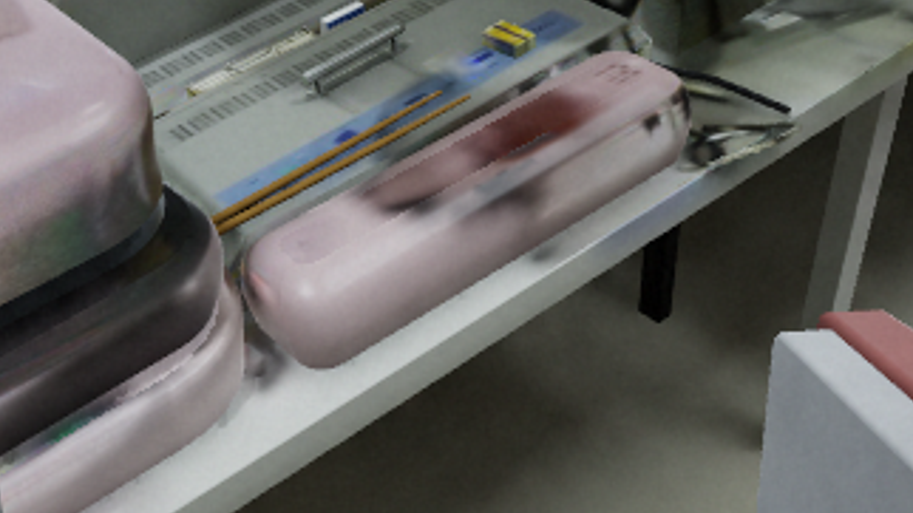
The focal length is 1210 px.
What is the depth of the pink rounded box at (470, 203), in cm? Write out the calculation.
Actual span ≈ 9.4 cm
Opposite edges: (436, 142), (505, 266)
Apparent span = sqrt((505 - 436)^2 + (266 - 142)^2) = 142 px
Distance = focal length * actual span / apparent span = 1210 * 9.4 / 142 = 80.1 cm
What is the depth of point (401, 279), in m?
0.74
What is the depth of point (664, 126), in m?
0.82
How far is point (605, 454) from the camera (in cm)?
156.1
